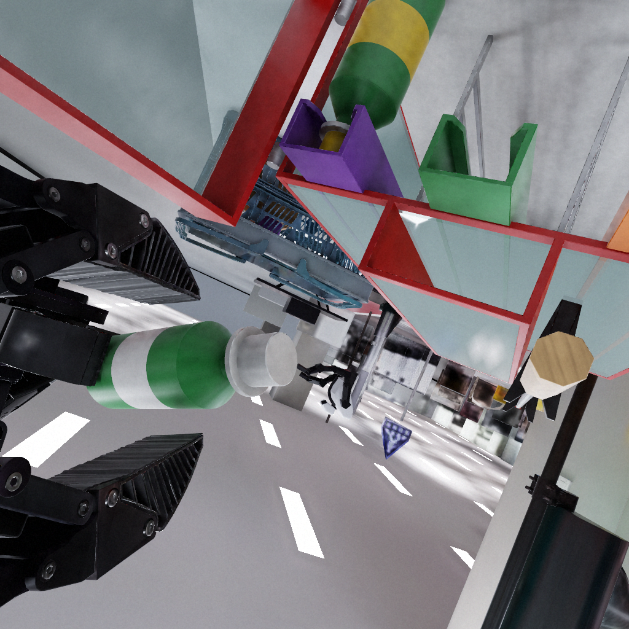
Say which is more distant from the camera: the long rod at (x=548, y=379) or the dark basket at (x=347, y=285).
The dark basket.

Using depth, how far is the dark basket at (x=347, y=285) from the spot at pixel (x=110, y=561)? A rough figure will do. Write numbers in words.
Fifty-two centimetres.

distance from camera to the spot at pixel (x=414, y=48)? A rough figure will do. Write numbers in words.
Twenty-one centimetres.

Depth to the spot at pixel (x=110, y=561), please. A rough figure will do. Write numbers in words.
Twelve centimetres.

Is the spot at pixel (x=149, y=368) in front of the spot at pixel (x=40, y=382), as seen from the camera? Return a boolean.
True

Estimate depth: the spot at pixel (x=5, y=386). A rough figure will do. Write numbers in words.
Thirty-three centimetres.

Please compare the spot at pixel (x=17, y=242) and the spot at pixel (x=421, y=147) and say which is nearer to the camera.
The spot at pixel (x=17, y=242).

